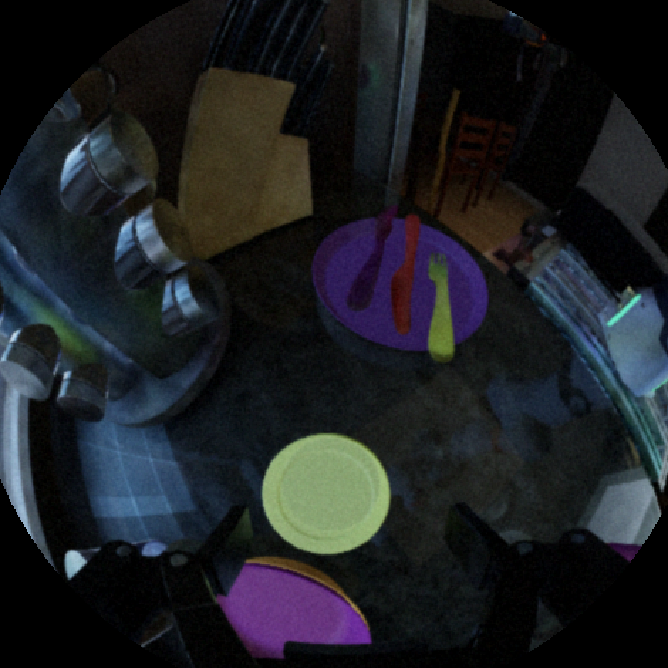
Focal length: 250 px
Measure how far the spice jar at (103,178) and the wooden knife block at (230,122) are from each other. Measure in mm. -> 173
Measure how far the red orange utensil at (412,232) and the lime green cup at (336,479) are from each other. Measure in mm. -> 271
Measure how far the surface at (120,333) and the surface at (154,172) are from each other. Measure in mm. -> 97
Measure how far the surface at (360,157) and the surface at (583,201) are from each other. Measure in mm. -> 474
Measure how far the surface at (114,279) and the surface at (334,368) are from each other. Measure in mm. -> 174
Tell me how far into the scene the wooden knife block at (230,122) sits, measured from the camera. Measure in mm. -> 167
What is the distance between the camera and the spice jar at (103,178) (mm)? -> 59
